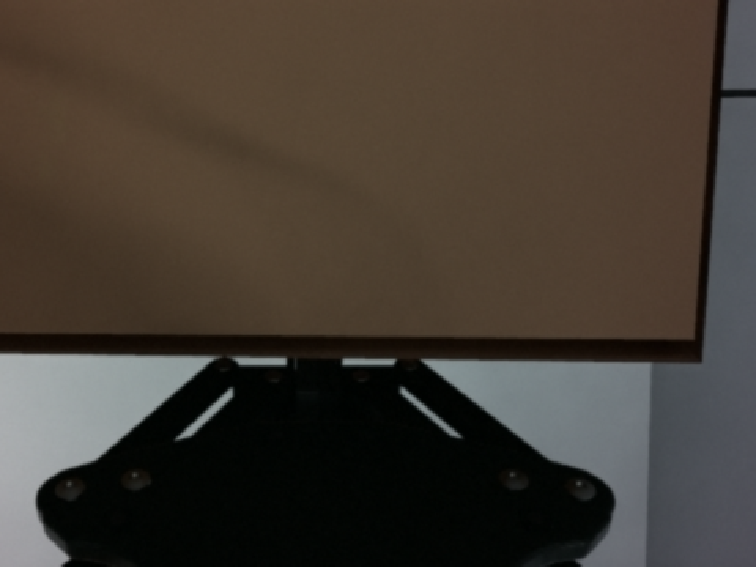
Under 0.37 m from my fingertips to pixel (246, 359)?
=> yep
Under 0.28 m from my fingertips to pixel (574, 460)?
=> nope
